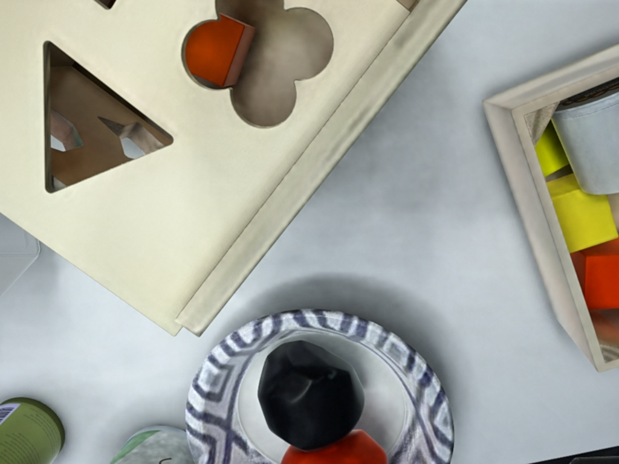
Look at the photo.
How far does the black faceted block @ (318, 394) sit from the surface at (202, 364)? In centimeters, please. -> 6.7 cm.
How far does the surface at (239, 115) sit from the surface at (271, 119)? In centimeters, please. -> 11.7 cm.
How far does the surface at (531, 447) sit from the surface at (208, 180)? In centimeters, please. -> 28.1 cm.
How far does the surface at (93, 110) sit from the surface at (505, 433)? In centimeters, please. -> 29.7 cm.
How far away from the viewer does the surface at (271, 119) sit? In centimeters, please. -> 29.3 cm.
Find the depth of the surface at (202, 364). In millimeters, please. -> 313 mm.
